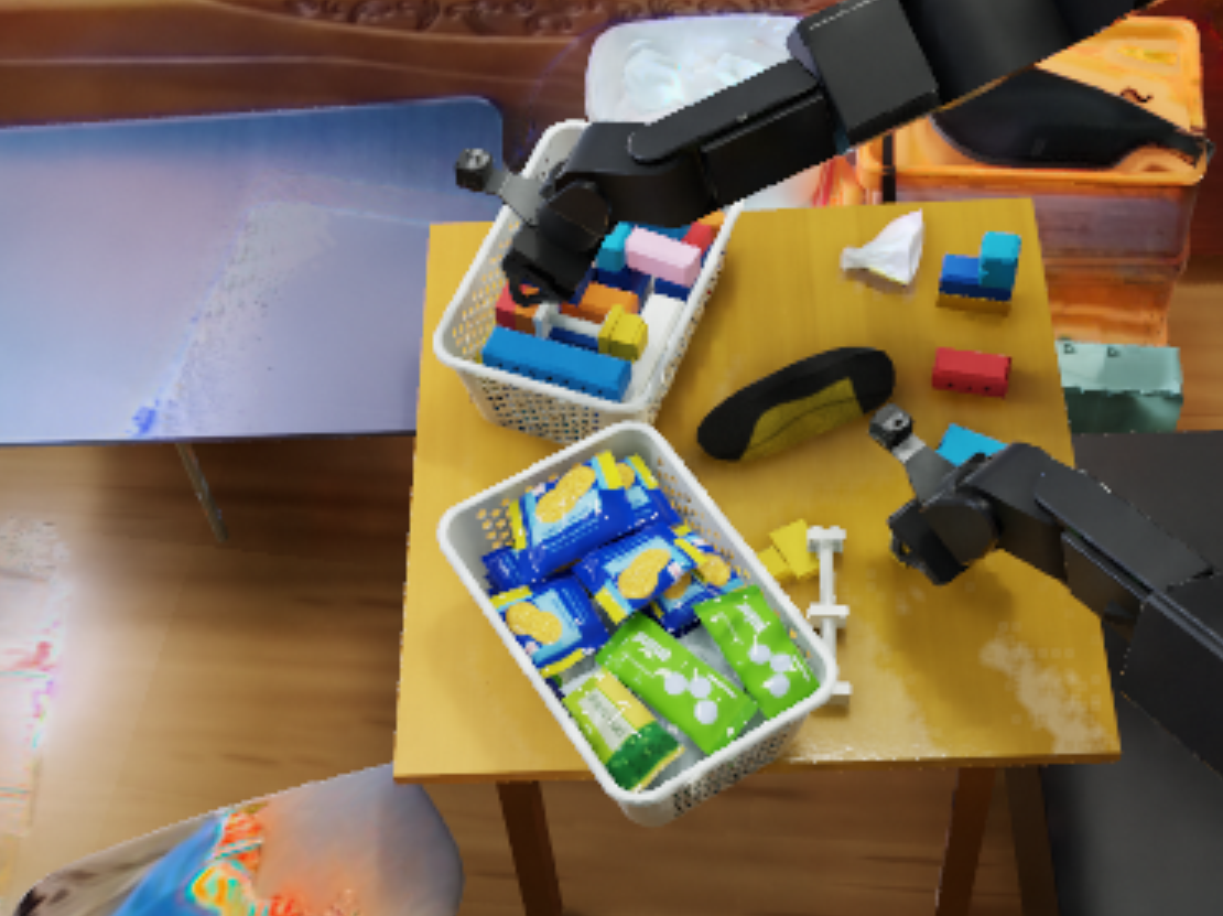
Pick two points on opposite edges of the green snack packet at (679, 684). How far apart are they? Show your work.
Physical size ≈ 12.6 cm
Opposite edges: (615, 631), (738, 733)
Size in pixels = √((738 − 615)² + (733 − 631)²) = 160 px
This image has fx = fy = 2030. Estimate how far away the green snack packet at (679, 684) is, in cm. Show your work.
Distance = focal length × physical size ÷ size in pixels = 2030 × 12.6 ÷ 160 = 159.9 cm
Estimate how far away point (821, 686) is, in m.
1.546
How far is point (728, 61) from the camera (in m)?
2.214
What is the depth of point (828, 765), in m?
1.614
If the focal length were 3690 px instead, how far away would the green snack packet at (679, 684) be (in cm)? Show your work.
Distance = focal length × physical size ÷ size in pixels = 3690 × 12.6 ÷ 160 = 290.6 cm
